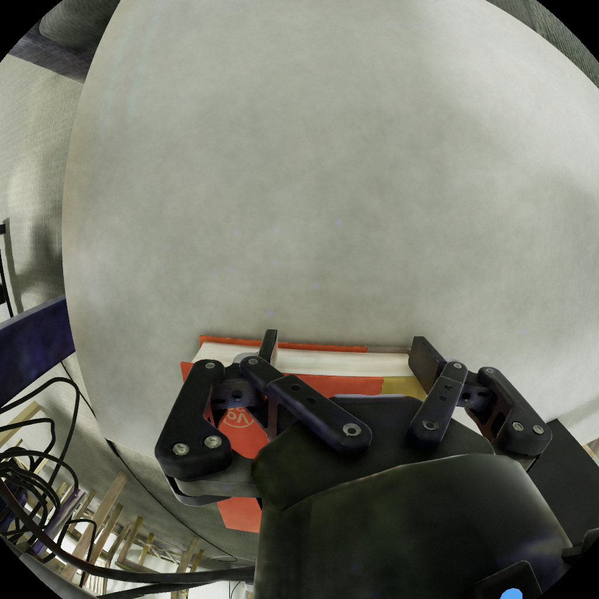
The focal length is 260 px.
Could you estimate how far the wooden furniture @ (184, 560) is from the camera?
Roughly 96.2 centimetres.

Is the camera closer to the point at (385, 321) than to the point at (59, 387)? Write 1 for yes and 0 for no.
1

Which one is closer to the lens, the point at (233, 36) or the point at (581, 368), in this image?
The point at (233, 36) is nearer the lens.

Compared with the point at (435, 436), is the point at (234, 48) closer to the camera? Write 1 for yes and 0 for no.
0

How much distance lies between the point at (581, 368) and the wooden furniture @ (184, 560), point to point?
approx 206.1 centimetres

